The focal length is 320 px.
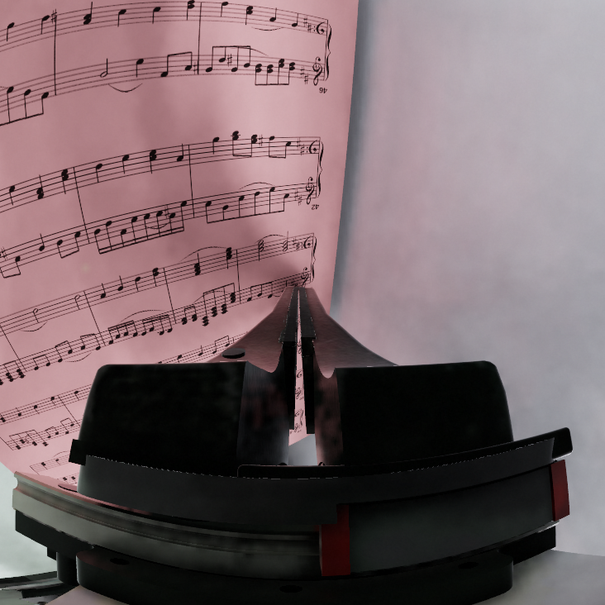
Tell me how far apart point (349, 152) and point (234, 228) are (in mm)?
66

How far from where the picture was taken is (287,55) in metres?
0.091

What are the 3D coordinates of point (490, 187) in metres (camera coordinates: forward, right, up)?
(0.084, 0.060, 0.037)

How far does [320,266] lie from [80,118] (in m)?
0.123

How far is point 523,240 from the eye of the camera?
8.0 cm

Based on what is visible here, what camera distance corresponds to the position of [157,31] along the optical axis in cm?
6.5

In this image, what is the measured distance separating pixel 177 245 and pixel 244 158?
41mm

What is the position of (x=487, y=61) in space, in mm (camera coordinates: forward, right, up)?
(67, 58, 76)

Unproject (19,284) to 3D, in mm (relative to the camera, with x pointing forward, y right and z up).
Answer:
(79, -100, 6)

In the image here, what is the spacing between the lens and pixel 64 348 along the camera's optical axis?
0.101m

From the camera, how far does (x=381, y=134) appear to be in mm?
116

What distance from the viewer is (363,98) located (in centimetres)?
11.7

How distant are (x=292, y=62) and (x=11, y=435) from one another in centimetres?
20.8

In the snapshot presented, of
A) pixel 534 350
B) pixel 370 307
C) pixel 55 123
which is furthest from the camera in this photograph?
pixel 370 307

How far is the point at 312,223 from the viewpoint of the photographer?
0.139 meters

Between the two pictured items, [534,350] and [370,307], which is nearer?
[534,350]

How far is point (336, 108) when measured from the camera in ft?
0.373

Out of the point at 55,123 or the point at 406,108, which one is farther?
the point at 406,108

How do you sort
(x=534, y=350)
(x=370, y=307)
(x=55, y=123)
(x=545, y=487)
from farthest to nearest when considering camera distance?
(x=370, y=307) → (x=534, y=350) → (x=55, y=123) → (x=545, y=487)

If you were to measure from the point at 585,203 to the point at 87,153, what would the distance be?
0.147 meters

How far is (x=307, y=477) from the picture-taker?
0.027m

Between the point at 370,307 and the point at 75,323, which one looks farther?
the point at 370,307

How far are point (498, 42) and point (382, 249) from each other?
9.8 centimetres
